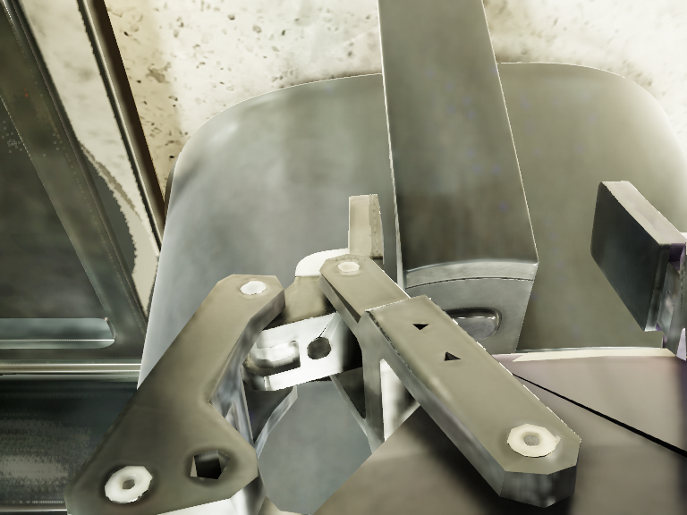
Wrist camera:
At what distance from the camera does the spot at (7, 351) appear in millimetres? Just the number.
354
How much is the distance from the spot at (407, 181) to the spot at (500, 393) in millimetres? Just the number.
92
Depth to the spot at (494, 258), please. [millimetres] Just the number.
150
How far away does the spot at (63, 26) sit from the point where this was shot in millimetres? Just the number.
229
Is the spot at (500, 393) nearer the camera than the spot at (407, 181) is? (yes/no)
Yes
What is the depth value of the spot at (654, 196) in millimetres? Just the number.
230
